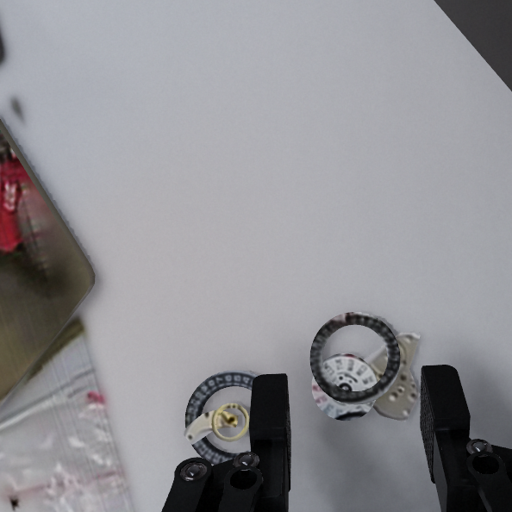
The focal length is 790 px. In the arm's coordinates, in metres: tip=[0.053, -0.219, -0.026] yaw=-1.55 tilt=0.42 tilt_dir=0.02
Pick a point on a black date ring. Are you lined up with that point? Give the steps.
Black date ring: at (351, 396)
Where the gripper would land: (350, 382)
Error right in the picture ≈ 0.000 m
Error up in the picture ≈ -0.003 m
Picture right, in the arm's axes = (cos(yaw), sin(yaw)) = (cos(-1.55), sin(-1.55)) = (0.021, -1.000)
Picture up, in the arm's axes = (-sin(yaw), cos(yaw)) = (1.000, 0.021)
Move = error right × picture right + error up × picture up = 0.000 × (0.021, -1.000) + (-0.003) × (1.000, 0.021) = (-0.003, 0.000) m
Target = tip + move = (0.053, -0.219) + (-0.003, 0.000) = (0.050, -0.219) m
Length of the move = √((-0.003)² + 0.000²) = 0.003 m
Lined up (within 0.02 m)? 0.003 < 0.02, so yes
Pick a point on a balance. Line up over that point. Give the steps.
Balance: at (207, 425)
Where the gripper would land: (350, 382)
Error right in the picture ≈ -0.037 m
Error up in the picture ≈ -0.008 m
Picture right, in the arm's axes = (cos(yaw), sin(yaw)) = (cos(-1.55), sin(-1.55)) = (0.021, -1.000)
Picture up, in the arm's axes = (-sin(yaw), cos(yaw)) = (1.000, 0.021)
Move = error right × picture right + error up × picture up = -0.037 × (0.021, -1.000) + (-0.008) × (1.000, 0.021) = (-0.009, 0.037) m
Target = tip + move = (0.053, -0.219) + (-0.009, 0.037) = (0.044, -0.182) m
Length of the move = √((-0.009)² + 0.037²) = 0.038 m
Lined up before moving (within 0.02 m)? 0.038 ≥ 0.02, so no
